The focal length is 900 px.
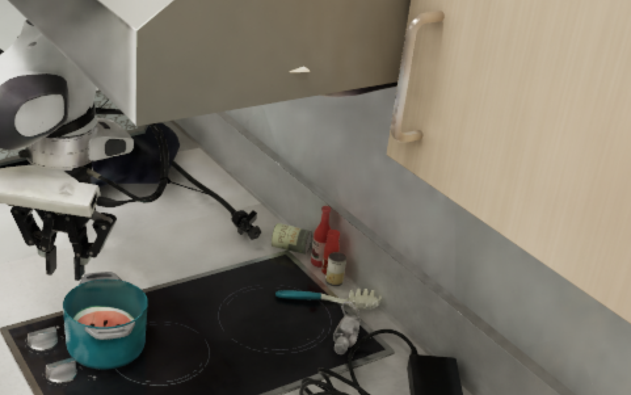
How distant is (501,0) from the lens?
0.646 m

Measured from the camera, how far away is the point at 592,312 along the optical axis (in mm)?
1101

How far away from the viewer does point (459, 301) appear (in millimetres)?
1304

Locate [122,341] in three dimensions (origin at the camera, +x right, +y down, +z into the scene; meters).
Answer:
(-0.260, 0.195, 1.213)

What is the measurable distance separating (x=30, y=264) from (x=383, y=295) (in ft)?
1.863

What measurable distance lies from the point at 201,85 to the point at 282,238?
896 millimetres

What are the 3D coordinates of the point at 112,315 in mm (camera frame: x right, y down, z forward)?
(-285, 165, 1260)

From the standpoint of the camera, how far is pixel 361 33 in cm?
71.6

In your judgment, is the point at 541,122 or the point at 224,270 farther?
the point at 224,270

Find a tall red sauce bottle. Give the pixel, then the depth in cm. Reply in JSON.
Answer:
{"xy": [319, 252], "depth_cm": 150.8}

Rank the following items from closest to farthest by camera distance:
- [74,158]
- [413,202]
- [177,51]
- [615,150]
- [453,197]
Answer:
[615,150] < [177,51] < [453,197] < [74,158] < [413,202]

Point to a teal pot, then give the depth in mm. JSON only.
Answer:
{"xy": [106, 343], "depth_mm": 1203}

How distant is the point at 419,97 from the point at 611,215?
20.2 cm

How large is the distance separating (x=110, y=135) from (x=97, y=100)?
0.761 m

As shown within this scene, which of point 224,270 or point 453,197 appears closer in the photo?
point 453,197

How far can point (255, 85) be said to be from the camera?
0.681m

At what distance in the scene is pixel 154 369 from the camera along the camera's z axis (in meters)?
1.249

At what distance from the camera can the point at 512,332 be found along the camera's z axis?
48.26 inches

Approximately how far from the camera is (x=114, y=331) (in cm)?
118.8
